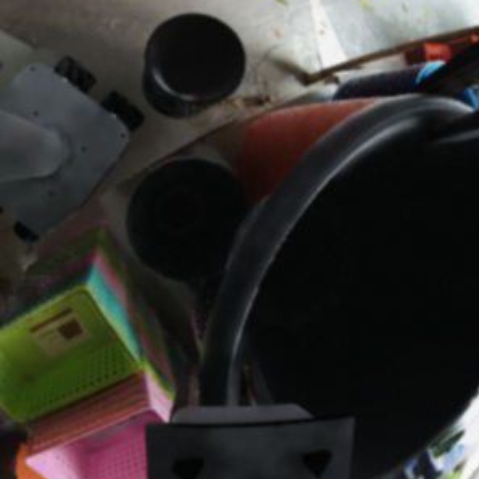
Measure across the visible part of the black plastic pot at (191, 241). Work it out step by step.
Real span ≈ 29.5 cm
Edge pixels: (159, 275), (209, 159)
Apparent span = √((209 - 159)² + (275 - 159)²) = 126 px
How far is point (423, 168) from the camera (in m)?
0.19
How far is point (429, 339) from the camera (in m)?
0.26
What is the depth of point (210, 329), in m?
0.12
